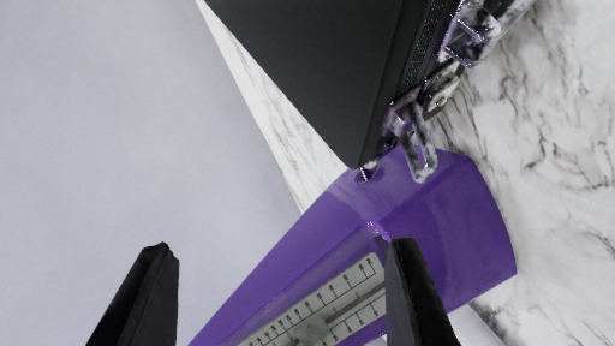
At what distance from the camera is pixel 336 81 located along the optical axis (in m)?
0.202

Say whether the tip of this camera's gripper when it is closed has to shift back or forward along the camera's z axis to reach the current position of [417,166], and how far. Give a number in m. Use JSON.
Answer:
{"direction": "forward", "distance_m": 0.088}

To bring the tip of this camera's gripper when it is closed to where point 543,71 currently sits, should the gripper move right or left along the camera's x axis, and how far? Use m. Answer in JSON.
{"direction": "right", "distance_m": 0.104}

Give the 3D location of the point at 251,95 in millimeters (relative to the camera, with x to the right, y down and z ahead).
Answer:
(-72, -99, 599)

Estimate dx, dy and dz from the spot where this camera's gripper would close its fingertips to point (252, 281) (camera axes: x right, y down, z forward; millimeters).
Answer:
(-28, 43, 177)

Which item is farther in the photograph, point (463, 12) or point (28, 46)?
point (28, 46)

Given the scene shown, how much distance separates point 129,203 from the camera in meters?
0.642

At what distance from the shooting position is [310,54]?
209mm

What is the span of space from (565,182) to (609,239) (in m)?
0.033

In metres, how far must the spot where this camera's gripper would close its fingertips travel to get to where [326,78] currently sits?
0.115

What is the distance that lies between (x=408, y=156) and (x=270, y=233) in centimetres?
59.0

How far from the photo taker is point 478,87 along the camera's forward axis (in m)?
0.229

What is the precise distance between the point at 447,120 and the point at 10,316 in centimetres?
62.6

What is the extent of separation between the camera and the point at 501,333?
373mm

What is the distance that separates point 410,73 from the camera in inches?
7.14

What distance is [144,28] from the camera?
1.889 feet

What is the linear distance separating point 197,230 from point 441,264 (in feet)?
1.652

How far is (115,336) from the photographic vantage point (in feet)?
0.289

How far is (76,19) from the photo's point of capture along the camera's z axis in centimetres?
53.7

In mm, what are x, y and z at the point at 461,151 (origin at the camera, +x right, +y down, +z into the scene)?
(91, -12, 274)

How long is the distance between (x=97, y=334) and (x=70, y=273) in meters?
0.624

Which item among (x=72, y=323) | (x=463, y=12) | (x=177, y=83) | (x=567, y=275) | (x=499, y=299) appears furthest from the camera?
(x=72, y=323)

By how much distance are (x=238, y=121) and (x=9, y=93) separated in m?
0.282

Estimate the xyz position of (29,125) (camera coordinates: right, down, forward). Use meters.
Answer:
(-0.328, -0.056, 0.551)

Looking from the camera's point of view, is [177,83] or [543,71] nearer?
[543,71]

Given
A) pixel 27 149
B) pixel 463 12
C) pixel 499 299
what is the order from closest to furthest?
pixel 463 12
pixel 499 299
pixel 27 149

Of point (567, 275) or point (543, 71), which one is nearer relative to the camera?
point (543, 71)
